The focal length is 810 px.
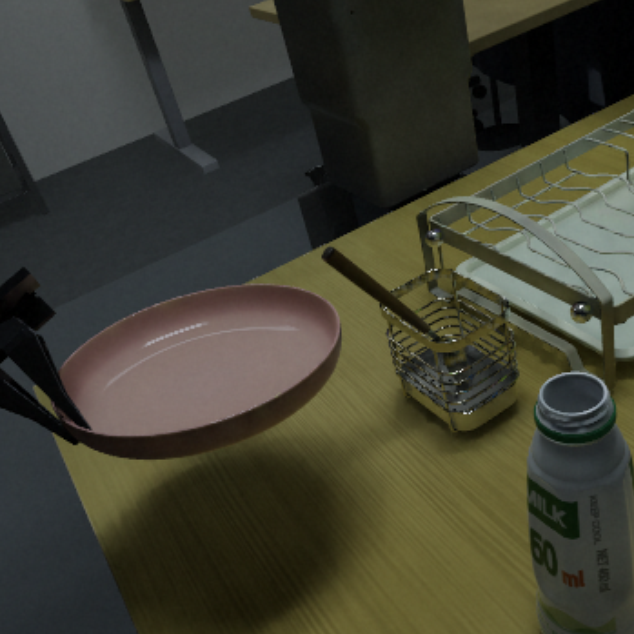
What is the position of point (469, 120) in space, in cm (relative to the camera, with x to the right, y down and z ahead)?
(20.4, -26.0, 107.5)

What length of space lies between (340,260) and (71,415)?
0.227 meters

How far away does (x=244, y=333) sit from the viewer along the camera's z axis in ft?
2.136

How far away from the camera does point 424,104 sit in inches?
40.56

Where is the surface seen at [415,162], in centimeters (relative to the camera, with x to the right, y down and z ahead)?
(12.9, -20.1, 105.7)

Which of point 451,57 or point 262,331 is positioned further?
point 451,57

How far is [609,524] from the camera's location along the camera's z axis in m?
0.410

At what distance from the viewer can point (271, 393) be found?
56.0cm

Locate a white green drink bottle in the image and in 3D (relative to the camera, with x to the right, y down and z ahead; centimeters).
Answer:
[604,496], at (14.7, 9.2, 40.1)

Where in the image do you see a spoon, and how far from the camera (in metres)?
[386,300], 0.642 metres

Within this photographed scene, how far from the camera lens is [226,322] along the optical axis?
667 millimetres

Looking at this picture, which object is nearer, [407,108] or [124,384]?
[124,384]

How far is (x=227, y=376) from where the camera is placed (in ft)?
1.942

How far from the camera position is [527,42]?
1.694 m

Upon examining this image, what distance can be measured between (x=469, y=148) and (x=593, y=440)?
30.17 inches

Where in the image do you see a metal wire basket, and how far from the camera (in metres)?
[469, 407], 0.679 metres

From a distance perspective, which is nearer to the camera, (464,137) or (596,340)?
(596,340)

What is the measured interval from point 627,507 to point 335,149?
78.4 cm

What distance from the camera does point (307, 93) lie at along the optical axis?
1079 mm

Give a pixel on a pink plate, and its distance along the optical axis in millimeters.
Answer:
(178, 400), 576 millimeters

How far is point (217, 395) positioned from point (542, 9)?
1325mm
